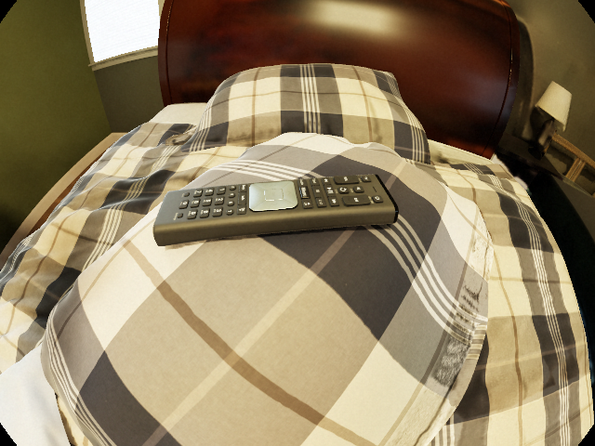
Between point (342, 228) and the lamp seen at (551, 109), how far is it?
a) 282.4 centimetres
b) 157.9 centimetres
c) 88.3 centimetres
b)
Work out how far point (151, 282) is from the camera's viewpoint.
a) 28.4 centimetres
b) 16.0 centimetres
b)
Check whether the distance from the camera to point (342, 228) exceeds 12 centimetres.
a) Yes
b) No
a)
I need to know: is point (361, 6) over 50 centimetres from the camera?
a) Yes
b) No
a)
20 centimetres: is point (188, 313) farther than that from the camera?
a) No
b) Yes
a)
